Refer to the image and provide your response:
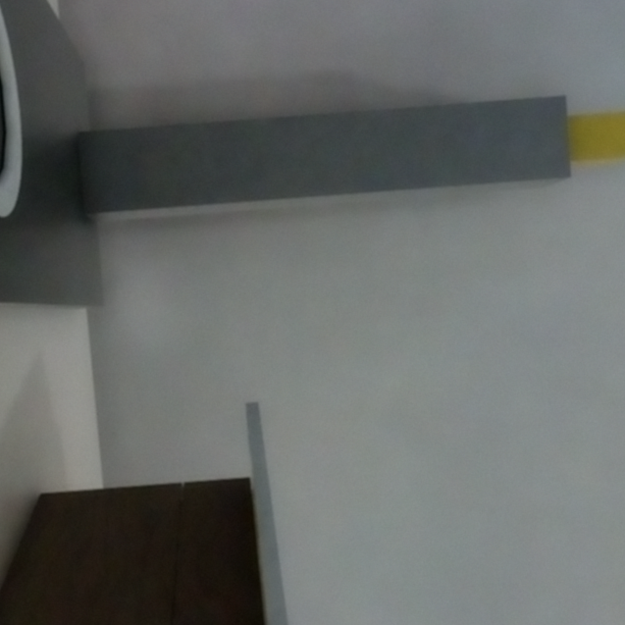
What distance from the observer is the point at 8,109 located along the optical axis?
22.4 cm

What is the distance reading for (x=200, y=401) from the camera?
39.9cm

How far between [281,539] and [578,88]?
0.819 feet

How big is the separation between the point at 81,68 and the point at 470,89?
174 mm

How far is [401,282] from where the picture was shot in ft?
1.329

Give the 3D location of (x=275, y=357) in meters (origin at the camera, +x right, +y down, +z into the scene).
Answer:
(-0.018, 0.021, 0.401)

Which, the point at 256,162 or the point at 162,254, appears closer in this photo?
the point at 256,162

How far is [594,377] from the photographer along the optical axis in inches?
16.44

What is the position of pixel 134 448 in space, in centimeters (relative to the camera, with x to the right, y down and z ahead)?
(-8.4, 6.4, 39.7)

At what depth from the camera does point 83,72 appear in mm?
358

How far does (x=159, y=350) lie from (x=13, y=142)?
18.4 cm

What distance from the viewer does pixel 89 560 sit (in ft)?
0.748

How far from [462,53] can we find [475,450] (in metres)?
0.184

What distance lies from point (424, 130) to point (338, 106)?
67mm

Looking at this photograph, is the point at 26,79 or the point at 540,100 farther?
the point at 540,100

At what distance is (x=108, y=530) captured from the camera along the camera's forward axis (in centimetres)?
24.4

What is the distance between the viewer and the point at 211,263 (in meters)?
0.395

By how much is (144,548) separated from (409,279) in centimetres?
21.1

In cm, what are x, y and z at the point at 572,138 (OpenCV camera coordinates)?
(10.2, -6.9, 35.3)

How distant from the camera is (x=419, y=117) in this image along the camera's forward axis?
34.2cm

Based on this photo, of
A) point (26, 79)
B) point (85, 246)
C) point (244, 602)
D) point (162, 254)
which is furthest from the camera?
point (162, 254)

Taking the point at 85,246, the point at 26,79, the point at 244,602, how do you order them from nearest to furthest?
1. the point at 244,602
2. the point at 26,79
3. the point at 85,246
